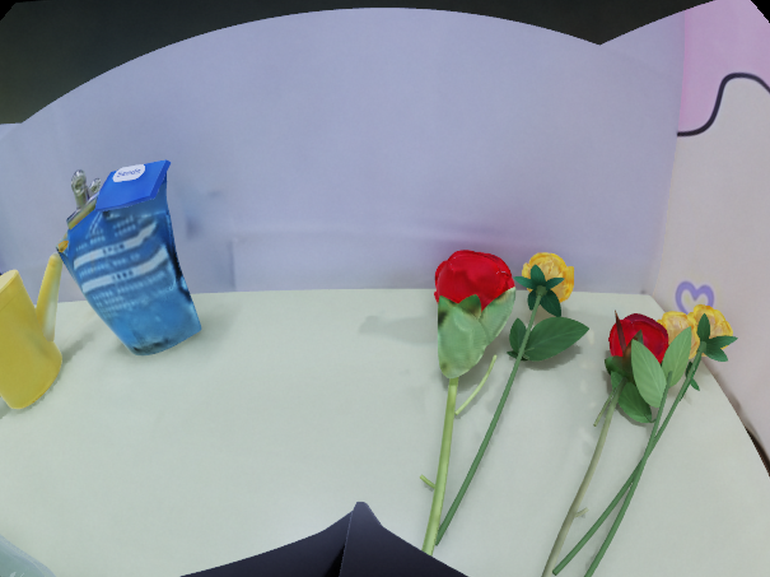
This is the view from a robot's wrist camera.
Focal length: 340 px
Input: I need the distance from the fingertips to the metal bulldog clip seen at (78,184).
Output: Something like 32.7 cm.
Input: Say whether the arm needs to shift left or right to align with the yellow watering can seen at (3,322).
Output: Left, I think.
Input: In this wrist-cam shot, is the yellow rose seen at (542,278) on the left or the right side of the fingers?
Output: right
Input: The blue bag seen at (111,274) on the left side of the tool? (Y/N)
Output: Y
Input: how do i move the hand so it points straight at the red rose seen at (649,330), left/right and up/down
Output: Just 21.1 cm to the right and 5.8 cm up.
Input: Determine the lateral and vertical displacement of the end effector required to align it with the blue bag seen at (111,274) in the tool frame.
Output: To center the blue bag seen at (111,274) on the tool axis, the gripper moves 22.0 cm to the left and 10.4 cm up.
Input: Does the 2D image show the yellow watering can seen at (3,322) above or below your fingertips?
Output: The yellow watering can seen at (3,322) appears above the fingertips in the 2D image.
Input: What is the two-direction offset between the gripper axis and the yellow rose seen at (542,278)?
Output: In the gripper's frame, pointing the fingers straight at the yellow rose seen at (542,278) calls for a shift of 13.9 cm to the right and 10.0 cm up.
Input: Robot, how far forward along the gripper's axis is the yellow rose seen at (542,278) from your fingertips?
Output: Roughly 16.1 cm.
